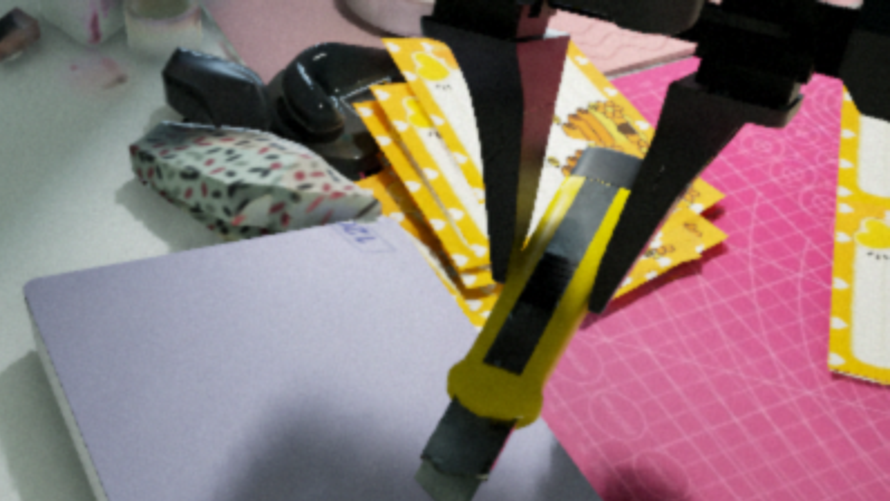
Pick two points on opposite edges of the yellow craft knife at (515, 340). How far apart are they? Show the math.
Real span ~ 2.3 cm
Edges: (485, 323), (556, 365)
Span in pixels = sqrt((556 - 485)**2 + (365 - 323)**2) = 82 px
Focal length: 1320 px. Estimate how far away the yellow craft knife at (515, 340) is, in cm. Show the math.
Distance = focal length * real span / span in pixels = 1320 * 2.3 / 82 = 37.0 cm
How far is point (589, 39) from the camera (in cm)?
61.0
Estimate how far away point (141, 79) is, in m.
0.60
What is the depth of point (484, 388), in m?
0.35
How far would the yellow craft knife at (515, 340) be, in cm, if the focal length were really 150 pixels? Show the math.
Distance = focal length * real span / span in pixels = 150 * 2.3 / 82 = 4.2 cm
